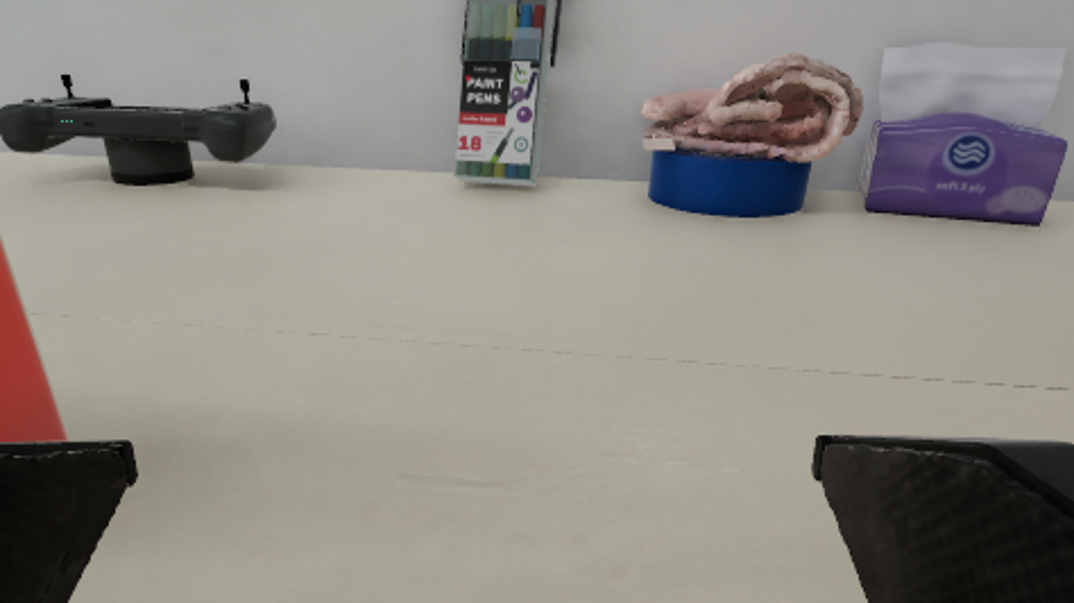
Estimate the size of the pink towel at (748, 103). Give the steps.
True size ~ 14.4 cm
Edges: (659, 95), (860, 114)
Size in pixels = sqrt((860 - 659)**2 + (114 - 95)**2) = 202 px
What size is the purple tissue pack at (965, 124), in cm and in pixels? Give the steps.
True size ~ 13.0 cm
Edges: (957, 219), (972, 45)
Size in pixels = sqrt((972 - 957)**2 + (219 - 45)**2) = 175 px
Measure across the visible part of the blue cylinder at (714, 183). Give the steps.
True size ~ 11.5 cm
Edges: (650, 179), (806, 190)
Size in pixels = sqrt((806 - 650)**2 + (190 - 179)**2) = 156 px
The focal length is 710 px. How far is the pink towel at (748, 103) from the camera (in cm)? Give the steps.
Depth = focal length * true size / size in pixels = 710 * 14.4 / 202 = 50.6 cm
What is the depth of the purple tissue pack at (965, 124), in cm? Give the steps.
Depth = focal length * true size / size in pixels = 710 * 13.0 / 175 = 52.7 cm
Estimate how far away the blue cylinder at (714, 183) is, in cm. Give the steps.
Depth = focal length * true size / size in pixels = 710 * 11.5 / 156 = 52.3 cm
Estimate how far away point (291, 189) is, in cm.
58.7
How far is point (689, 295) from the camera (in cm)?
36.7
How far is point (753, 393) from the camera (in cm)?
27.0
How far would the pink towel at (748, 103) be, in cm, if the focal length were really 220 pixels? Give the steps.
Depth = focal length * true size / size in pixels = 220 * 14.4 / 202 = 15.7 cm
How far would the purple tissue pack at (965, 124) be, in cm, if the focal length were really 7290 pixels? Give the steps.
Depth = focal length * true size / size in pixels = 7290 * 13.0 / 175 = 541.5 cm
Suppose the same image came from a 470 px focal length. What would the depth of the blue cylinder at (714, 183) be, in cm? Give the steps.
Depth = focal length * true size / size in pixels = 470 * 11.5 / 156 = 34.6 cm
